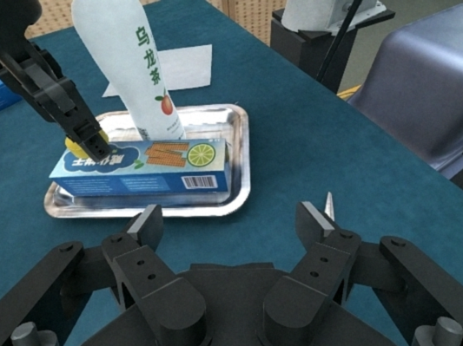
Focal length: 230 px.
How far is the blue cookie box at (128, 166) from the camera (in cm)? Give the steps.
Real size ≈ 21.2 cm
Endpoints: (53, 169), (229, 164)
Size in pixels = √((229 − 53)² + (169 − 164)²) = 176 px
Depth = focal length × real size ÷ size in pixels = 230 × 21.2 ÷ 176 = 27.7 cm
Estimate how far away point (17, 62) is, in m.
0.153
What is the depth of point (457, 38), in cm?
36.8
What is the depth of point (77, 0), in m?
0.186
